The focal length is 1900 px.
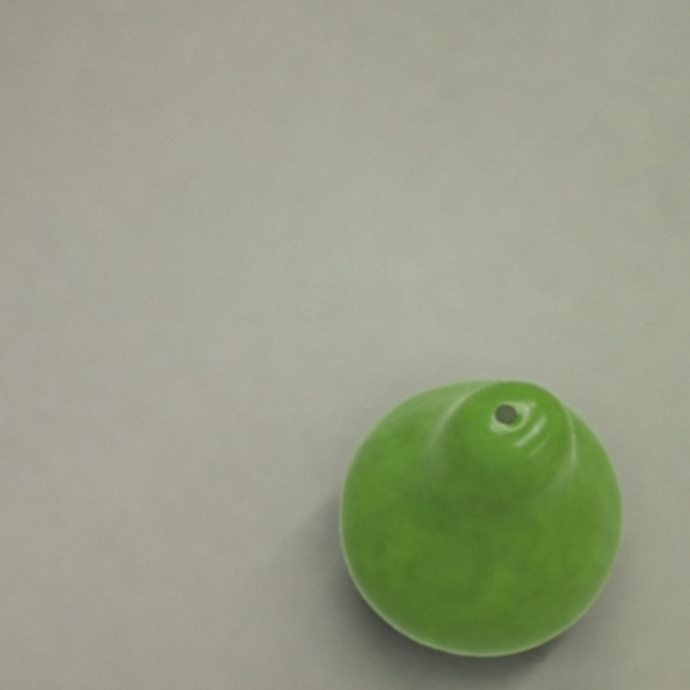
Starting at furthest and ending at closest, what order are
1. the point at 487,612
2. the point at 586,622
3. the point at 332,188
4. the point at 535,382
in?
the point at 332,188 → the point at 535,382 → the point at 586,622 → the point at 487,612

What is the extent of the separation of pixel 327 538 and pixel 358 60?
179 mm

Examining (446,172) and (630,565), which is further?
(446,172)

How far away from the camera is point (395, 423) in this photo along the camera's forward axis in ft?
1.670

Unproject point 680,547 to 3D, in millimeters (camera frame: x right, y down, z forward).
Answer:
(96, 58, 543)

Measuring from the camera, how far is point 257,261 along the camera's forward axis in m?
0.601

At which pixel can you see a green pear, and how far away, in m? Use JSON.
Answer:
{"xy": [532, 487], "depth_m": 0.463}

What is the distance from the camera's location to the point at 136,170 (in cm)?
62.2

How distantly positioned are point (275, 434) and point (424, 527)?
0.311 feet

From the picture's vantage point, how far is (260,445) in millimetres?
566

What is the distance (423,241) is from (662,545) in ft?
0.414

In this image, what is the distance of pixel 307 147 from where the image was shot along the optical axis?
624 millimetres

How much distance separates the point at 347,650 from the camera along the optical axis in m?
0.531

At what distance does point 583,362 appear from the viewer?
1.893 feet

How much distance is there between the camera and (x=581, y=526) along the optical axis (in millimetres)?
486

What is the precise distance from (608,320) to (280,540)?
0.124 m

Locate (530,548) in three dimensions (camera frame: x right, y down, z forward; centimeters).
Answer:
(4.7, 5.1, 47.9)

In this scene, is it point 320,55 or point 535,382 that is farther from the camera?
point 320,55
